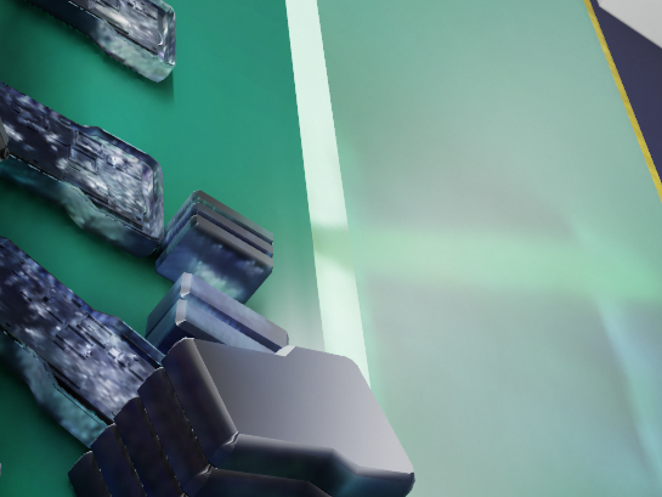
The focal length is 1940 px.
the shell near (307,391) depth (from camera) - 109 centimeters
the spot at pixel (400,253) vs the spot at pixel (238,413) depth delta - 57 centimeters
estimated 3D distance, the dark circuit board near (123,216) to the shell near (307,391) - 28 centimeters
the dark circuit board near (123,216) distance from viewpoint - 132 centimeters
Euclidean the spot at pixel (247,213)–the spot at pixel (341,299) - 10 centimeters
distance camera to the spot at pixel (341,299) - 148 centimeters
distance from camera to the spot at pixel (253,385) - 106 centimeters
the spot at pixel (73,191) z-depth - 130 centimeters
